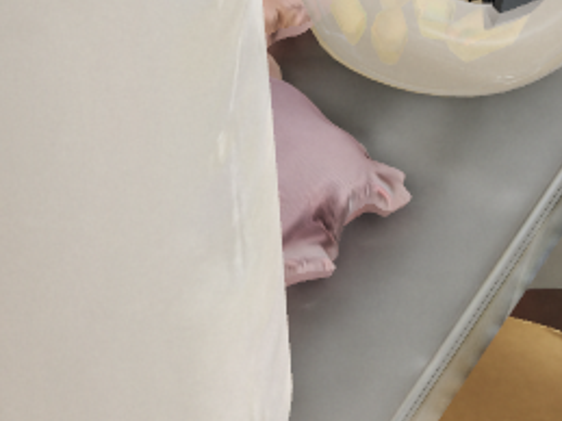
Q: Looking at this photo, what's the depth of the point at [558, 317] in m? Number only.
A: 2.61
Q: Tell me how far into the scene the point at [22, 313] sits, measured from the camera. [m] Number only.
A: 1.95
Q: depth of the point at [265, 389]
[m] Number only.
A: 2.04
